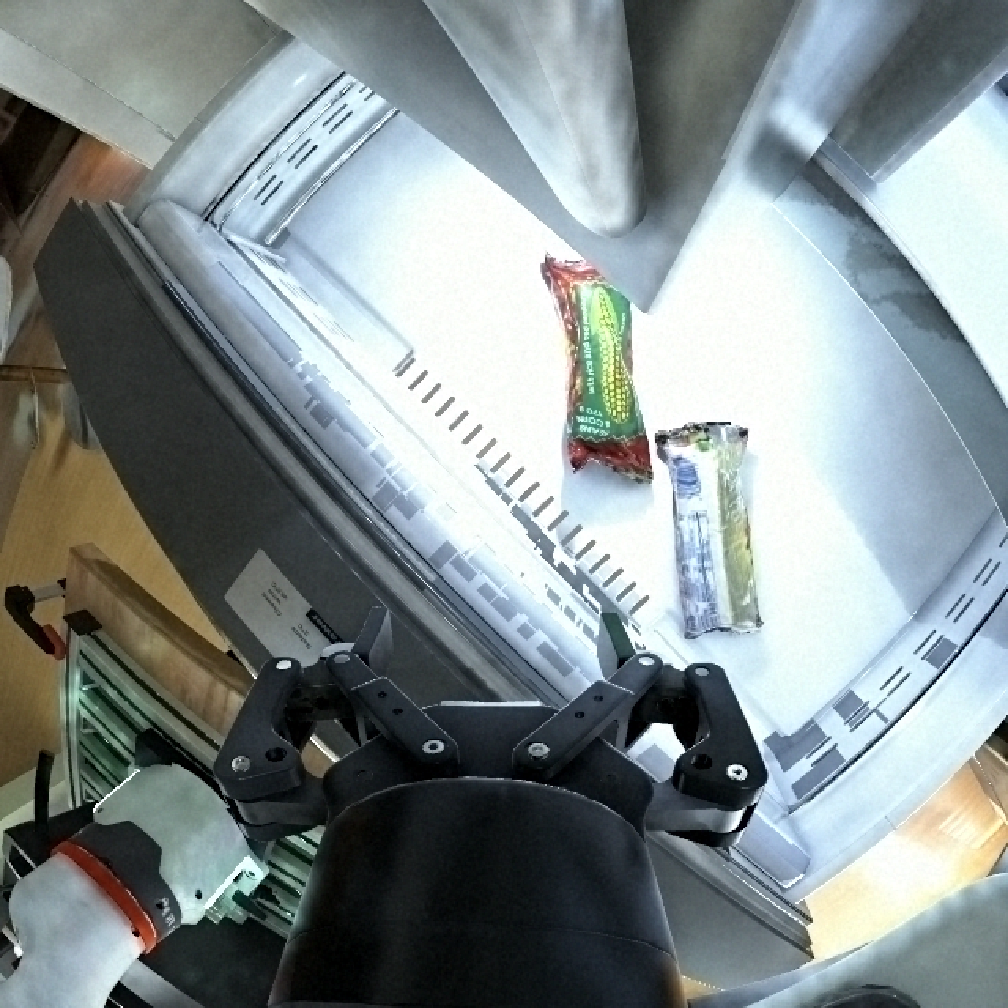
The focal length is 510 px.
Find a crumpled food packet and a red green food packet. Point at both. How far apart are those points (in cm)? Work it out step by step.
Crumpled food packet: pixel (726, 541), depth ≈ 33.7 cm
Red green food packet: pixel (604, 350), depth ≈ 33.1 cm
Gap across the image ≈ 15.9 cm
Depth gap = 33.7 - 33.1 = 0.6 cm
Straight-line distance = sqrt(gap across the image^2 + depth gap^2) = sqrt(15.9^2 + 0.6^2) = 15.9 cm
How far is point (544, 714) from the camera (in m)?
0.135
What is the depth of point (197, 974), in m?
0.293
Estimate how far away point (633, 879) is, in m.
0.068
